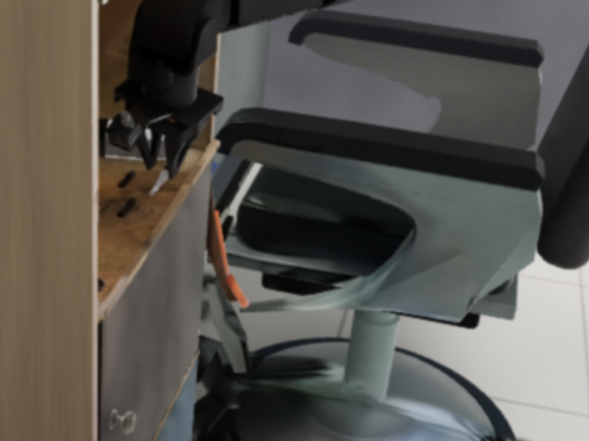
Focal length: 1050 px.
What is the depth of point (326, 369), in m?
2.257
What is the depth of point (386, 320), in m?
2.057
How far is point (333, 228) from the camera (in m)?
1.756
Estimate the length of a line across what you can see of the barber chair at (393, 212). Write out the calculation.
Actual size ≈ 51.8 cm
Edges: (217, 133), (521, 270)
Size in pixels = √((521 - 217)² + (270 - 133)²) = 333 px
